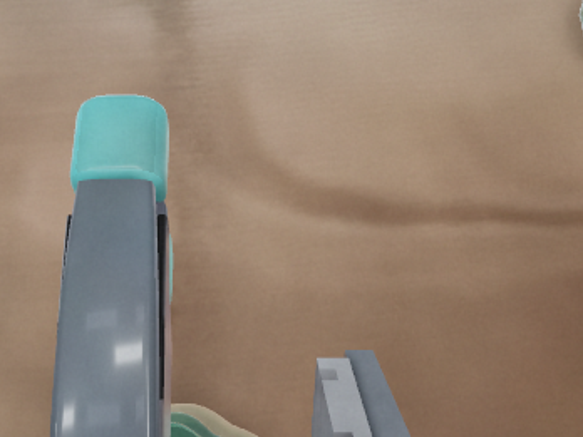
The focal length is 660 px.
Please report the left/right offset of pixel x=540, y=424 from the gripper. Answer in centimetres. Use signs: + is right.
+13.9
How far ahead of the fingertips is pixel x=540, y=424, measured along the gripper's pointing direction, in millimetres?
131
